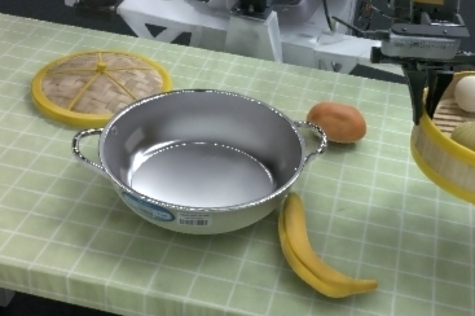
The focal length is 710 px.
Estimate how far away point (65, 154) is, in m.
1.031
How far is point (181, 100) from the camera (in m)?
1.072
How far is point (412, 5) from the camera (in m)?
0.863
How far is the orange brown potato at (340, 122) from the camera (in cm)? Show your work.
Physical span ≈ 9.3 cm
Edges: (307, 115), (366, 128)
Span in pixels = √((366 − 307)² + (128 − 115)²) = 60 px
Distance from the camera = focal length × physical span / span in pixels = 710 × 9.3 / 60 = 110.1 cm
